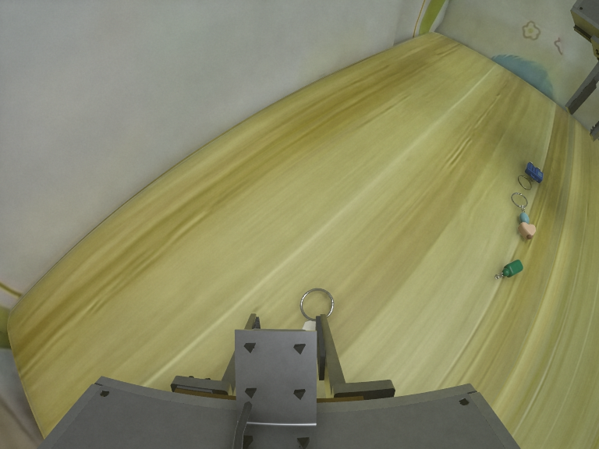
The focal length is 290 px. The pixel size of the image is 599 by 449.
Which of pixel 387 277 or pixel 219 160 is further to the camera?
pixel 219 160

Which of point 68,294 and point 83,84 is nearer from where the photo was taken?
point 83,84

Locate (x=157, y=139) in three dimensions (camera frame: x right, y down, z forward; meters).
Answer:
(-0.143, -0.085, 0.257)

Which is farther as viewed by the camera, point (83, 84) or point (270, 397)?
point (83, 84)

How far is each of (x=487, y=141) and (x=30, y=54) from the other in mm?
487

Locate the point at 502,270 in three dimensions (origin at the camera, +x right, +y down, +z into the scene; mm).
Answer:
(195, 44, 225)

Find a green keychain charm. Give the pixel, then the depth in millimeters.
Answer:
[512,271], 219 millimeters

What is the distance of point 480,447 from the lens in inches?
2.40

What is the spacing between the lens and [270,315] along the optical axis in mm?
217

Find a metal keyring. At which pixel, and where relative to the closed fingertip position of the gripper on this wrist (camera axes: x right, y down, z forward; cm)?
(311, 325), offset (1.7, 0.5, 1.8)

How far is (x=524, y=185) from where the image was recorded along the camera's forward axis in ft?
0.944

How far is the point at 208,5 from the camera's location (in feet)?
0.611

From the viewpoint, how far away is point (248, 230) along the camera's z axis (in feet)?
0.841

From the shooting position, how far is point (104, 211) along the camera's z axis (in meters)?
0.258

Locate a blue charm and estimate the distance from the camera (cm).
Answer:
[535, 172], 28.7 cm

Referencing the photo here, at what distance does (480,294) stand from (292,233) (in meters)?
0.183

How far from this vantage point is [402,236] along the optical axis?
25.2 centimetres

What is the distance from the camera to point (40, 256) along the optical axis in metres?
0.211

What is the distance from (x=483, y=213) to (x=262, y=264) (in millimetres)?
236

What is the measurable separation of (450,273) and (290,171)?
185 millimetres
